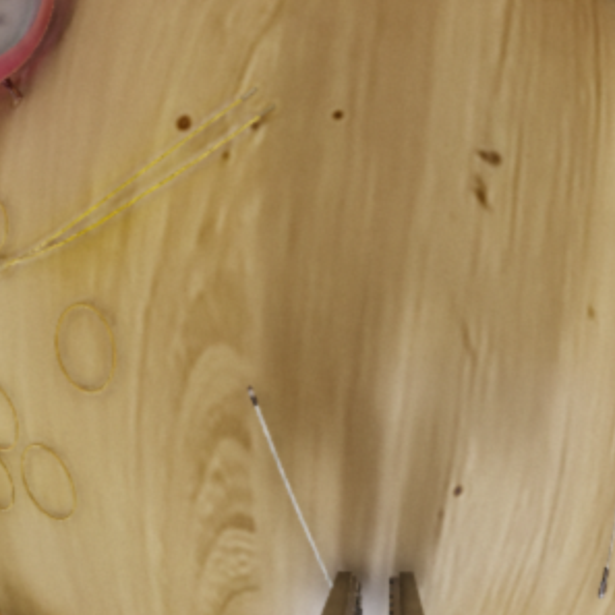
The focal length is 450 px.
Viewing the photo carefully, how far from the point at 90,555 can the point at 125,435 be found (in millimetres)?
59

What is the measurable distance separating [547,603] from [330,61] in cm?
19.6

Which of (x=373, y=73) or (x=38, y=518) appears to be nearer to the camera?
(x=373, y=73)

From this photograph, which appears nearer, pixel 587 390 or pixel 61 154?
pixel 587 390

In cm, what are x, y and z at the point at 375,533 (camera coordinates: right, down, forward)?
(2.0, 7.0, 12.7)

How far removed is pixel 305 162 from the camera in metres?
0.131

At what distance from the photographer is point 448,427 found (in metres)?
0.123

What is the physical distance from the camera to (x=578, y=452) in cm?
11.5

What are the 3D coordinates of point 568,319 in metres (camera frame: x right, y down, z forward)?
(0.075, 0.001, 0.116)

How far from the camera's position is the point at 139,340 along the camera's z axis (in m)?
0.141

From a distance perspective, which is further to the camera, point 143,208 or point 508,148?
point 143,208

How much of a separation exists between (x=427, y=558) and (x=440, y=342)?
0.070 metres

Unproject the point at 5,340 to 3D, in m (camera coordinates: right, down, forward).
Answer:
(-0.121, 0.007, 0.154)

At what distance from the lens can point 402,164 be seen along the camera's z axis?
12.6 centimetres

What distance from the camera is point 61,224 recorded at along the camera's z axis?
14.8 centimetres

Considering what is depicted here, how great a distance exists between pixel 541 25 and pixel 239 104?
0.332 feet

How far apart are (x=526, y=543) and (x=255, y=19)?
0.646ft

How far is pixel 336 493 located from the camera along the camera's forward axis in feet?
0.424

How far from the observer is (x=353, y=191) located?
12.8 cm

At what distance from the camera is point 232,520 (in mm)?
136

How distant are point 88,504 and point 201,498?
5.1cm
